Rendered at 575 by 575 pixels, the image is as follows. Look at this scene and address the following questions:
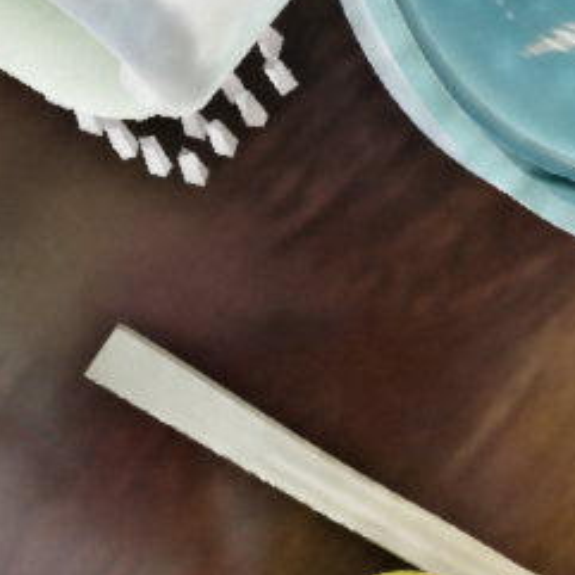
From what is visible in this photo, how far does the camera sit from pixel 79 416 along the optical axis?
5.10 inches

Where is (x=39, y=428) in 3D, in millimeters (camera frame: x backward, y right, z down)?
(-129, -42, 25)

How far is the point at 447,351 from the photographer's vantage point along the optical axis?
0.13 metres

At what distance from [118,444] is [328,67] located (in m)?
0.07

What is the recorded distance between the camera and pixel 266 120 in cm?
12.2

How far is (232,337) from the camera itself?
12.9 cm

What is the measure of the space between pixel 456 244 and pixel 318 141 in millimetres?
30

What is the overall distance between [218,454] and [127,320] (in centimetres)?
2.9

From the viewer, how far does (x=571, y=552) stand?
0.15m

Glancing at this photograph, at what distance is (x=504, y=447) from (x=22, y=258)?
0.09 m

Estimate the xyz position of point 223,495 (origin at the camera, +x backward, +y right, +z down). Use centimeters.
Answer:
(-13.5, -1.2, 3.9)

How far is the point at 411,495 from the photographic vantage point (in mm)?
139

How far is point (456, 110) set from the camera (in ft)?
0.23

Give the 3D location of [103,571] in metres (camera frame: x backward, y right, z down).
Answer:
(-0.136, -0.034, 0.053)

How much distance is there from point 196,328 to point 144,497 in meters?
0.03

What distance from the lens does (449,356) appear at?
13.4 centimetres

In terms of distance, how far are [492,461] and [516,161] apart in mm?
64

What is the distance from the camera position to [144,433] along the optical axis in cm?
13.1
